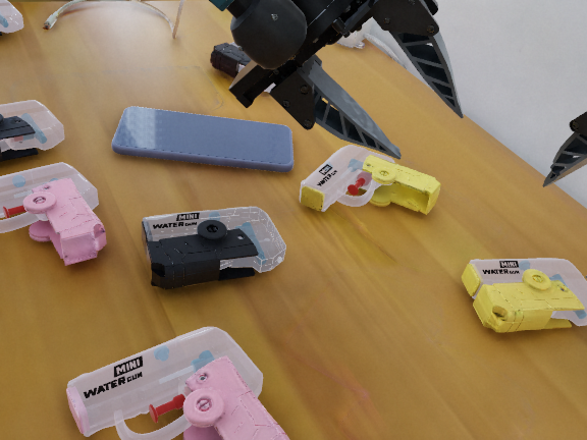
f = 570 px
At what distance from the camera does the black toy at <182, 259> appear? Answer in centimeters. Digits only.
37.4
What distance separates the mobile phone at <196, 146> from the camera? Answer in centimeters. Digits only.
50.8
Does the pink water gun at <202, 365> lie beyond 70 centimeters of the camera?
no
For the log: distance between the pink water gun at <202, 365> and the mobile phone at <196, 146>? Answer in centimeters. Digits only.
24.3
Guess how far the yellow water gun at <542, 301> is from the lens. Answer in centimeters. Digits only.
39.6
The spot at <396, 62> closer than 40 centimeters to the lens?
no
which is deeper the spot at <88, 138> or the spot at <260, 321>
spot at <88, 138>
